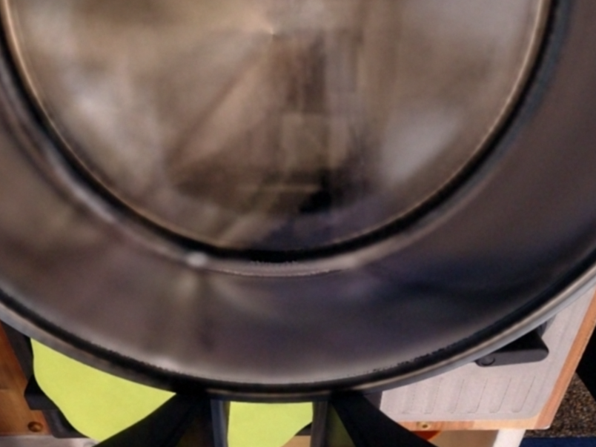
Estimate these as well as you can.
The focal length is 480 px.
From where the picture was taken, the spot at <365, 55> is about 7.5cm away.
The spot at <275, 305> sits 8.6cm from the camera.
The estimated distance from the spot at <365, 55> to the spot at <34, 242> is 5.8cm.
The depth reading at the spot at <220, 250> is 9.2cm.
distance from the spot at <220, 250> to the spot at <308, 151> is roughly 2.6cm
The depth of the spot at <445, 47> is 7.5cm.
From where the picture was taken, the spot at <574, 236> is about 6.4cm away.
